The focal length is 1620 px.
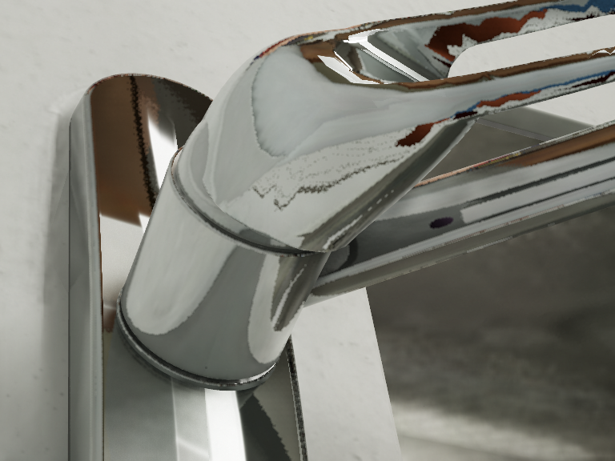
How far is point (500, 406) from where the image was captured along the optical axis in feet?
2.321

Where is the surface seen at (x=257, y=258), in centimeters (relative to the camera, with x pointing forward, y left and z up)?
(37.1, 1.1, -0.6)

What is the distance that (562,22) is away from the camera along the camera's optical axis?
384 millimetres

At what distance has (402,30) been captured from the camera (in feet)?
1.246

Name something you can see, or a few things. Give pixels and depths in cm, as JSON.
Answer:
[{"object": "chrome faucet", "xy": [343, 114], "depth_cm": 35.5}]

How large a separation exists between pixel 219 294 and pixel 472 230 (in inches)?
2.56

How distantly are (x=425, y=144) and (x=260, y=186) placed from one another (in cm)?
3.8

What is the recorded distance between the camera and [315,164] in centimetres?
35.7

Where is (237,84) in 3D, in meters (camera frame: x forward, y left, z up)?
(0.369, 0.016, 0.033)

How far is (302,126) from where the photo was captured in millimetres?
355

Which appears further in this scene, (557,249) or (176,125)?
(557,249)

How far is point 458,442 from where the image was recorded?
0.688 m

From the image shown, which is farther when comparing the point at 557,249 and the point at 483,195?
the point at 557,249

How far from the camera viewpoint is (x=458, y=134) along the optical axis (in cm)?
36.3

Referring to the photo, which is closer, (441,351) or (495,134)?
(495,134)

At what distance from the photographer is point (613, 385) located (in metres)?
0.726

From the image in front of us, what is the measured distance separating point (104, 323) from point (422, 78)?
0.099m

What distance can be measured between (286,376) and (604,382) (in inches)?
13.49
